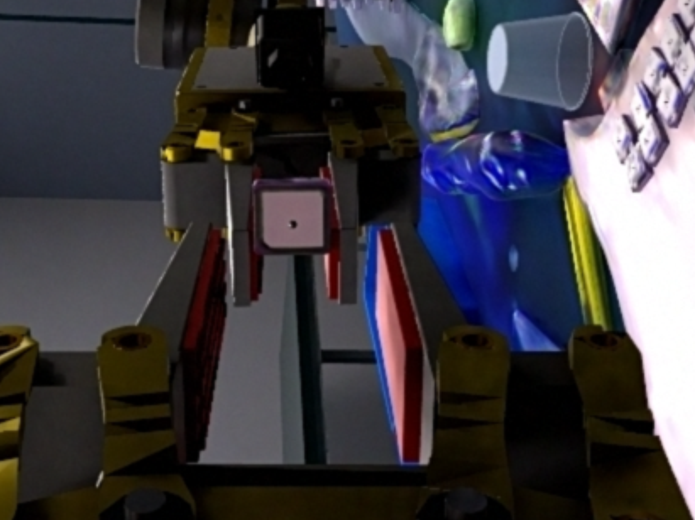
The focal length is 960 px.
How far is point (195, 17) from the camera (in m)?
0.583
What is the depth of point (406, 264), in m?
0.188
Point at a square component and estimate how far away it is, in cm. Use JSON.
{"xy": [306, 218], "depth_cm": 26.2}
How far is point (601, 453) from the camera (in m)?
0.121
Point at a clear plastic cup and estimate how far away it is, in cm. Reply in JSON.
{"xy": [538, 49], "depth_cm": 69.4}
